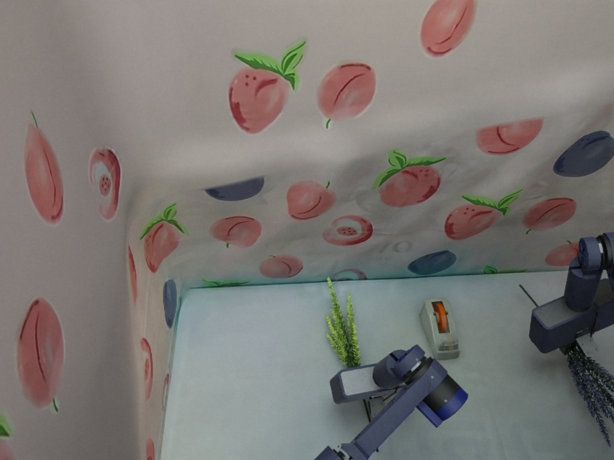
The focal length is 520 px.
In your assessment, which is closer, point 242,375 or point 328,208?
point 328,208

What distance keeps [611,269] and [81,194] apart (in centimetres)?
75.5

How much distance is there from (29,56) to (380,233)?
0.715m

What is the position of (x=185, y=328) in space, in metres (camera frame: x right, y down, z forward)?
(-0.268, 0.217, 1.137)

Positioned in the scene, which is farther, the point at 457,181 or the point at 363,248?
the point at 363,248

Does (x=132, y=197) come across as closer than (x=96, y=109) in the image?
No

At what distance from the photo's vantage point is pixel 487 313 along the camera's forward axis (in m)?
1.151

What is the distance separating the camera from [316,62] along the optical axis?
0.763 meters

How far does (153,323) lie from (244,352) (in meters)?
0.214

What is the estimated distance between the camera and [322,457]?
69.6 centimetres

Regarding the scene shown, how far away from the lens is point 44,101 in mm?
540

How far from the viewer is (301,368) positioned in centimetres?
106.9

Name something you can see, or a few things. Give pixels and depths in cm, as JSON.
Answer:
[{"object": "orange disc", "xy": [436, 308], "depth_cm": 110.1}]

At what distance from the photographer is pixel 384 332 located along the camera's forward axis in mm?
1123

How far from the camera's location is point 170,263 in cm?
108.2

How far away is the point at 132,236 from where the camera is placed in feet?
2.882

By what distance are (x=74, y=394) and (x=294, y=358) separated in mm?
564

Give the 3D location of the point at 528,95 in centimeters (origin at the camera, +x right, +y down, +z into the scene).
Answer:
(34.2, -20.8, 82.2)
